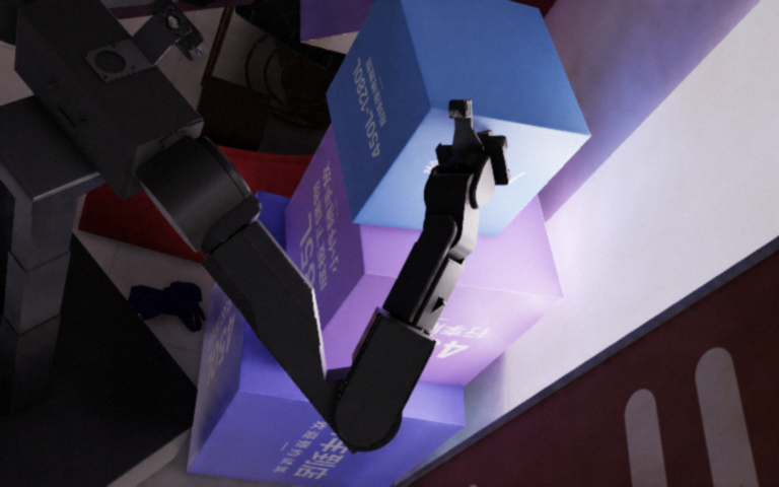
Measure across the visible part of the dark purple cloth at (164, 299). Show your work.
Actual span ≈ 19.6 cm
Endpoints: (130, 291), (201, 309)
Span in pixels = √((201 − 130)² + (309 − 291)²) = 73 px
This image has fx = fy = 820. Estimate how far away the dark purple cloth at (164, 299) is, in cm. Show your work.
Depth = focal length × actual span ÷ span in pixels = 820 × 19.6 ÷ 73 = 220.2 cm
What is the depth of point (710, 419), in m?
1.028
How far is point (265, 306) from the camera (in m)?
1.064
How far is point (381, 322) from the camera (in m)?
1.050
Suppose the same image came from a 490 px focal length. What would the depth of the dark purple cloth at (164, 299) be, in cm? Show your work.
Depth = focal length × actual span ÷ span in pixels = 490 × 19.6 ÷ 73 = 131.6 cm
